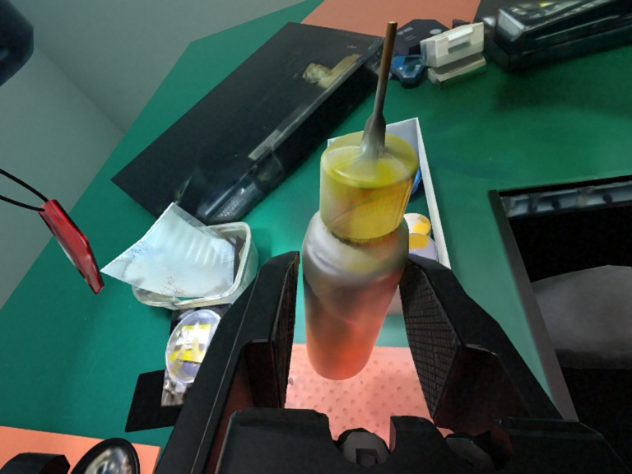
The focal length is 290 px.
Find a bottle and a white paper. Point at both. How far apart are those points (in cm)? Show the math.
Bottle: at (337, 255), depth: about 7.6 cm
White paper: at (179, 257), depth: about 23.5 cm
Difference in the image plane: about 11.9 cm
Depth difference = 23.5 - 7.6 = 15.9 cm
Total distance = sqrt(difference in the image plane^2 + depth difference^2) = sqrt(11.9^2 + 15.9^2) = 19.9 cm
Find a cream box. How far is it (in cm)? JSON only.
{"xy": [432, 53], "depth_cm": 36.0}
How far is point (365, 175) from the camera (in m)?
0.060
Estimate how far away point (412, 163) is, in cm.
6.3
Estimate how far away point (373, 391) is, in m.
0.201
